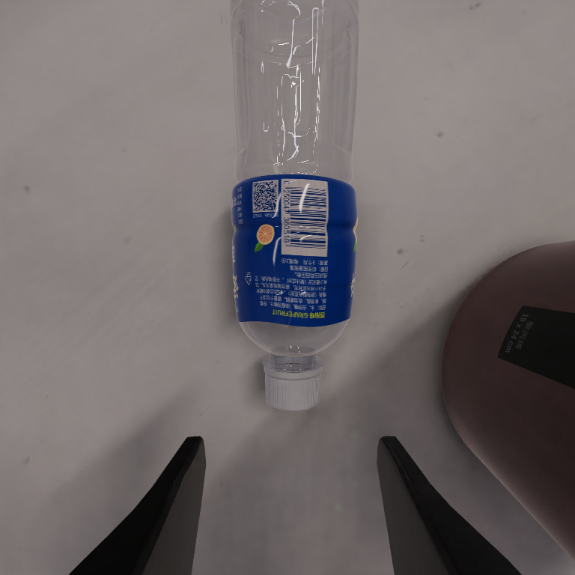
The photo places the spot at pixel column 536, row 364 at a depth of 15 centimeters.
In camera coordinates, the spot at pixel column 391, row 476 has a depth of 11 centimeters.
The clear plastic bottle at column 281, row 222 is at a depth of 16 centimeters.
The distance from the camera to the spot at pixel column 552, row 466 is 14 centimeters.
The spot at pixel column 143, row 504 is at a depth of 10 centimeters.
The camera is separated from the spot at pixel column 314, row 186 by 16 centimeters.
